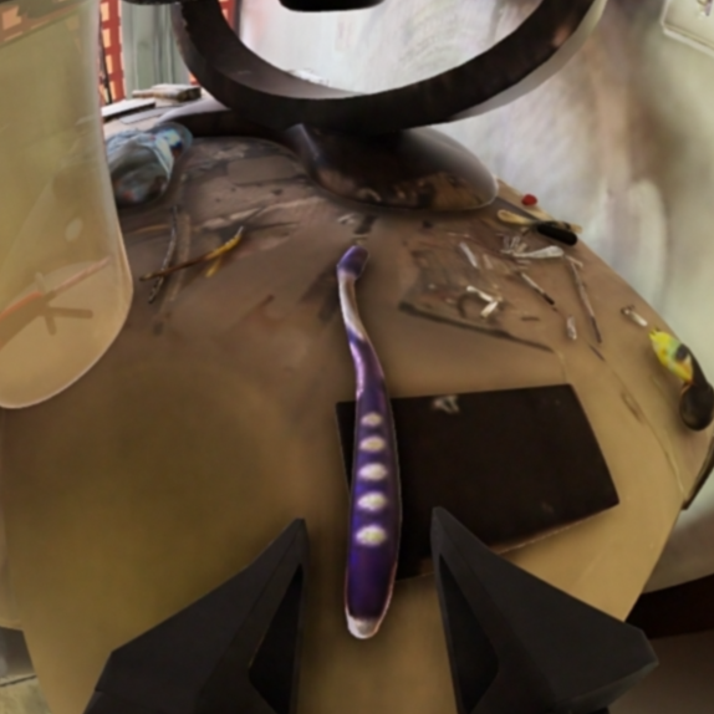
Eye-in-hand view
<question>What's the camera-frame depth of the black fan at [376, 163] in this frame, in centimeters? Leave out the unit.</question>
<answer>25.0</answer>
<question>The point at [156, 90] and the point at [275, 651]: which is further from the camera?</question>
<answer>point at [156, 90]</answer>
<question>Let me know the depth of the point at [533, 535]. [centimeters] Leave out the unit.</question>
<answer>11.4</answer>
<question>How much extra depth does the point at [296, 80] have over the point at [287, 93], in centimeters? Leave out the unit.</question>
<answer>4.6</answer>
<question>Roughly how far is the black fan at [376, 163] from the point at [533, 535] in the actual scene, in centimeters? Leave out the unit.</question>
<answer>26.1</answer>
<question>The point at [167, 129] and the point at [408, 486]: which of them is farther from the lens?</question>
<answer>point at [167, 129]</answer>
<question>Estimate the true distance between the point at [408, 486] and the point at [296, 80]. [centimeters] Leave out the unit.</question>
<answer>44.8</answer>
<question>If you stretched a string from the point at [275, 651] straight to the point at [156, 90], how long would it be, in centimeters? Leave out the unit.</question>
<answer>88.9</answer>
